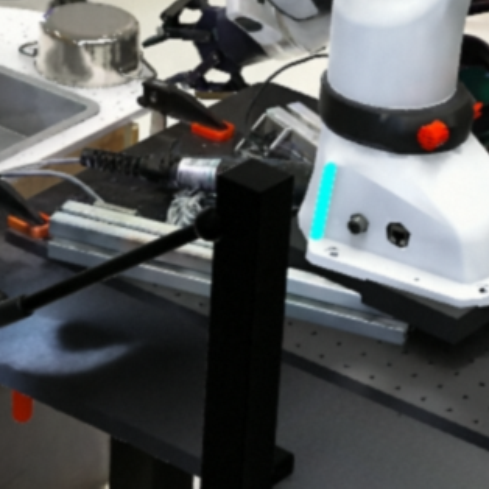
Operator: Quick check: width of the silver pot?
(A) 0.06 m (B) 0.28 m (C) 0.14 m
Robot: C
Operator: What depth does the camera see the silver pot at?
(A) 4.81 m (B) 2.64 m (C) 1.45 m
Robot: B
